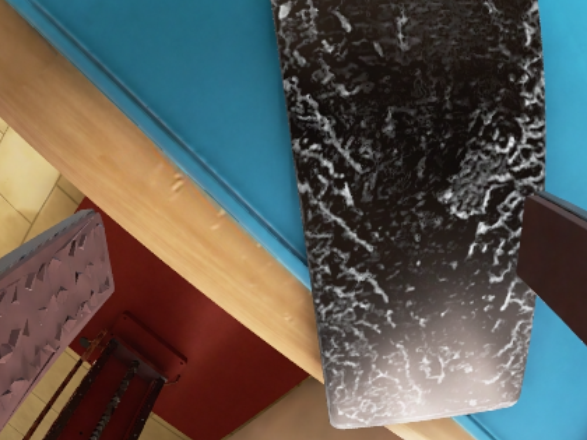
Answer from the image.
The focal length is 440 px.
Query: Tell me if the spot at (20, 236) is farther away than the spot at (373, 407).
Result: yes
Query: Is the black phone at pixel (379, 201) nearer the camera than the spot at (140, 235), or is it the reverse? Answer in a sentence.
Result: The black phone at pixel (379, 201) is closer.
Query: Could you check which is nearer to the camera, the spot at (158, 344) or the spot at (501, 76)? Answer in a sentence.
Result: The closer one is the spot at (501, 76).
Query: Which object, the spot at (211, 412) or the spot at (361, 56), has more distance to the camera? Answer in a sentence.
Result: The spot at (211, 412) is further.
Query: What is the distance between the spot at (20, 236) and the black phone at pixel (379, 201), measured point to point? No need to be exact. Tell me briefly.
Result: Close to 126 centimetres.
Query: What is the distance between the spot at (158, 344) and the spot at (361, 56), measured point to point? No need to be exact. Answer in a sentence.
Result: I get 84 centimetres.
